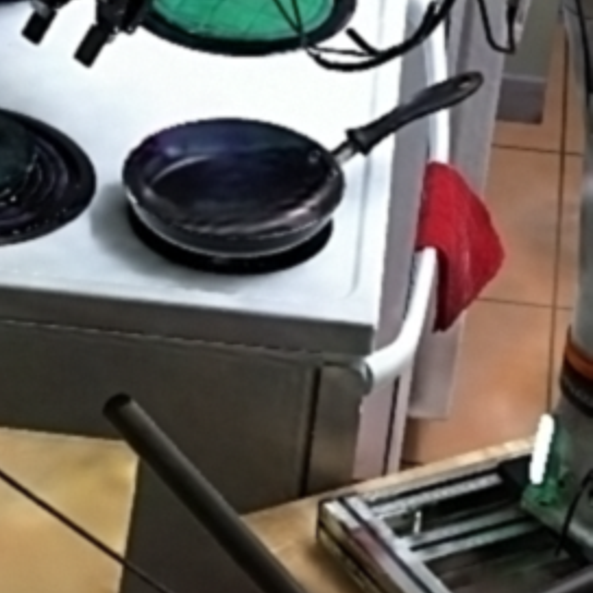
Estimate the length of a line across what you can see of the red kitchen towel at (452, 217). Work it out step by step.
Real span ≈ 14.0 cm
Opposite edges: (441, 163), (470, 304)
Apparent span = √((470 - 441)² + (304 - 163)²) = 144 px
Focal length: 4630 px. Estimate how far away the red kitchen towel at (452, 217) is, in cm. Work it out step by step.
Depth = focal length × real span / apparent span = 4630 × 14.0 / 144 = 450.1 cm
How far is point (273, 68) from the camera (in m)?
4.561
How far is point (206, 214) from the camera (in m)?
4.326
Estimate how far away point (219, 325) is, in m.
4.234
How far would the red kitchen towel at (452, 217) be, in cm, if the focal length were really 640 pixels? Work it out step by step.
Depth = focal length × real span / apparent span = 640 × 14.0 / 144 = 62.2 cm
